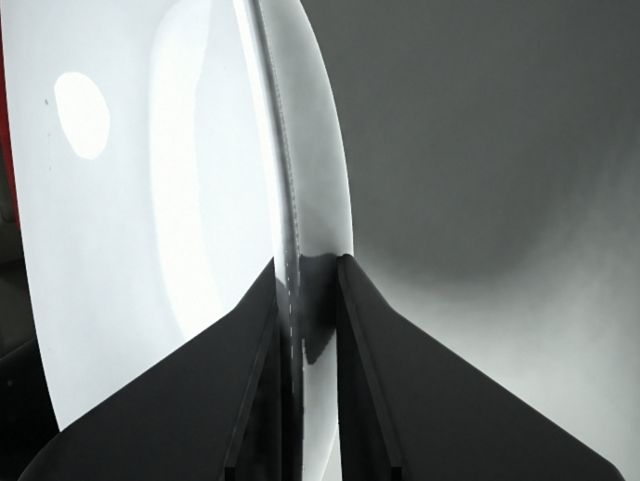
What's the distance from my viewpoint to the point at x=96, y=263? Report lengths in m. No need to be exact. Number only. 0.28
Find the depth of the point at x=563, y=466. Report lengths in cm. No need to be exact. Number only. 8
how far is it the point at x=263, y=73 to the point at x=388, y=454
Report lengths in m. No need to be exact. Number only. 0.05
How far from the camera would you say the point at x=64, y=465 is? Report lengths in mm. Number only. 77
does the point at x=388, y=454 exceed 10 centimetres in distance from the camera no
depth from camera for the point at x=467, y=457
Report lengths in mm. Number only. 79
